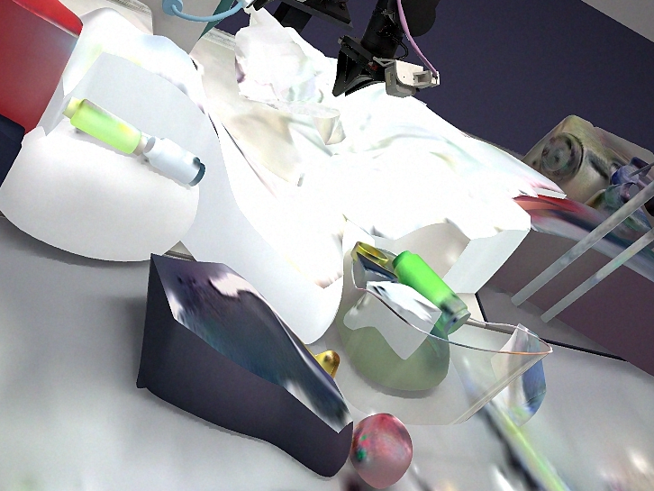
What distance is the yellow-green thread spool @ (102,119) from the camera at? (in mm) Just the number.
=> 876
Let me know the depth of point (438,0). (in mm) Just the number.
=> 1111
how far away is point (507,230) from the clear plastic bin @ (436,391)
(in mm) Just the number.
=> 333
